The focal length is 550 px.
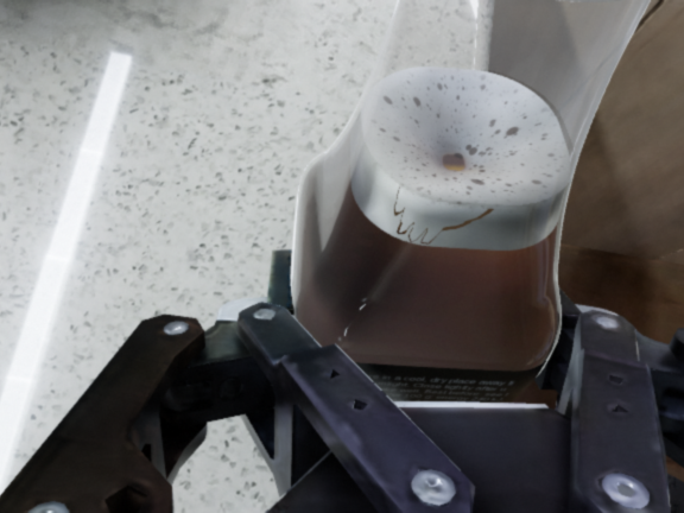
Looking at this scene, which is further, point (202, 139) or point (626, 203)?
point (626, 203)

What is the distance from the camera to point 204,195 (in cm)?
28.6

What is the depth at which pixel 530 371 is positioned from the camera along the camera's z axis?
128 mm

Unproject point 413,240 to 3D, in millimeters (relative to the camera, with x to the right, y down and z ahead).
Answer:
(13, -3, 104)

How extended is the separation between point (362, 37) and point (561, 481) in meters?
0.29

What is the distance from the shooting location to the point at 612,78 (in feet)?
2.04

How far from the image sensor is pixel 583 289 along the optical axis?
1.22 metres

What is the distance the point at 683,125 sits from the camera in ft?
2.25

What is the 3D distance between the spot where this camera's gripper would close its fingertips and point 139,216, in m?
0.16

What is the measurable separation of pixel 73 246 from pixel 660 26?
0.55 m

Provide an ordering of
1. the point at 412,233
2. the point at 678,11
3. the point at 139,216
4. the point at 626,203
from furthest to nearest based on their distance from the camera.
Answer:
1. the point at 626,203
2. the point at 678,11
3. the point at 139,216
4. the point at 412,233

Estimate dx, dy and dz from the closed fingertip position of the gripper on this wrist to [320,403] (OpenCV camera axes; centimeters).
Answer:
(-2.0, 1.7, -8.6)

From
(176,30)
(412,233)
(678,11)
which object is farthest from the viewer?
(678,11)

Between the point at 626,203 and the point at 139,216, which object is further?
the point at 626,203

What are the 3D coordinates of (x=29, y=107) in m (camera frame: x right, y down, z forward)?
(-0.168, -0.080, 0.289)

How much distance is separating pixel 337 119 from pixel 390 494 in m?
0.26

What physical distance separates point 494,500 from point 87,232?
251 millimetres

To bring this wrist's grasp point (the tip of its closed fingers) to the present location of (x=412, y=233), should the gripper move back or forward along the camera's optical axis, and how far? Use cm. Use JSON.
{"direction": "back", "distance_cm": 7.0}

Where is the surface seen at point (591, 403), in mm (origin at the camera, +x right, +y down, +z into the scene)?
(40, 24, 92)

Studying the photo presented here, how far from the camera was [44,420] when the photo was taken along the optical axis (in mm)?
249

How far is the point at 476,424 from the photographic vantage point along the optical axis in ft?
0.31

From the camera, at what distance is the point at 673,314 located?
123.2 centimetres

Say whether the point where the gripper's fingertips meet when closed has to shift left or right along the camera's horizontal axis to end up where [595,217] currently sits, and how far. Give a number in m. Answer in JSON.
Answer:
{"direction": "right", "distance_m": 0.423}

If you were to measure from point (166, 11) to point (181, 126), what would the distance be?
0.07 meters

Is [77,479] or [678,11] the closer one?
[77,479]

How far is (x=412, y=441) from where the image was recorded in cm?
8.0
